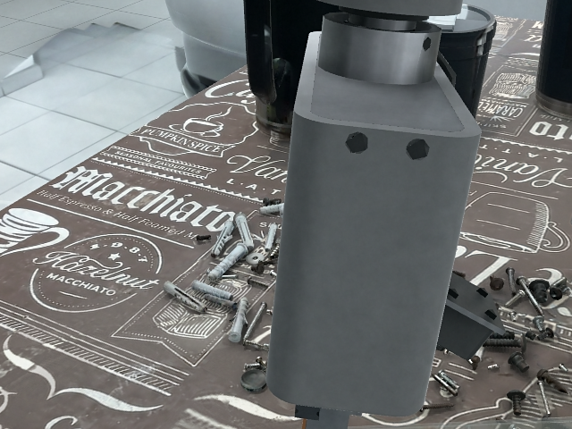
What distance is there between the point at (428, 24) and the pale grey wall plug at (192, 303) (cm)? They're about 29 centimetres apart.
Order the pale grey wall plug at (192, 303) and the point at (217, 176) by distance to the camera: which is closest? The pale grey wall plug at (192, 303) is closer to the camera.
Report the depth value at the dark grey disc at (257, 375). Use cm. 42 centimetres.
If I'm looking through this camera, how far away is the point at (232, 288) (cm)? 50 centimetres from the camera.
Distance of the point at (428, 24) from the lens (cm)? It's roughly 23 centimetres from the lens.
